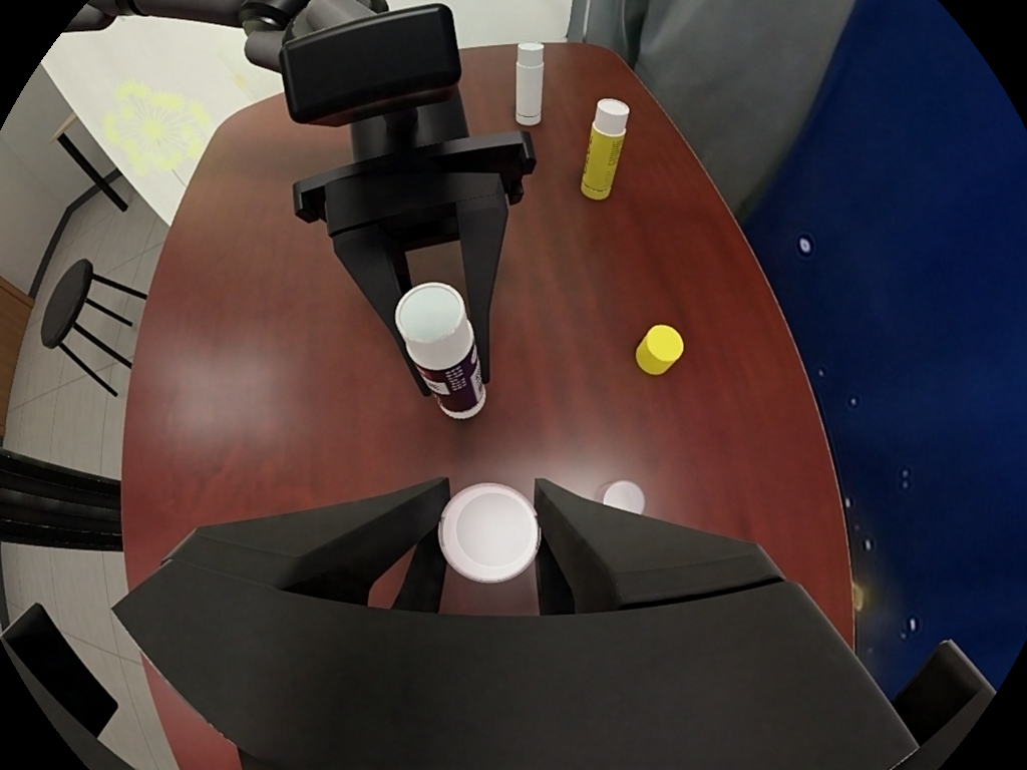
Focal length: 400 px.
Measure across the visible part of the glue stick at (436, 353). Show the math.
True size ≈ 2.3 cm
Edge pixels: (413, 361), (474, 341)
Size in the image = √((474 - 413)² + (361 - 341)²) = 64 px
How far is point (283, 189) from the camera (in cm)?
31.9
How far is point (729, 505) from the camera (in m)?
0.226
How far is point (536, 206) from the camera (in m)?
0.302
